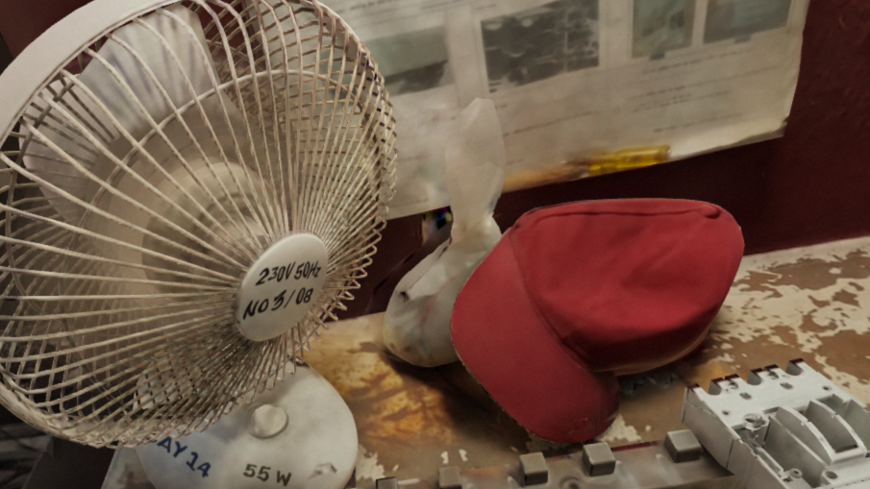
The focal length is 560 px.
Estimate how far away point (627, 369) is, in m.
0.45
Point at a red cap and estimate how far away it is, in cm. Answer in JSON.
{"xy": [665, 281], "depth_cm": 42.0}
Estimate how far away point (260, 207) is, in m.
0.26
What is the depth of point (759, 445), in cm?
31.8
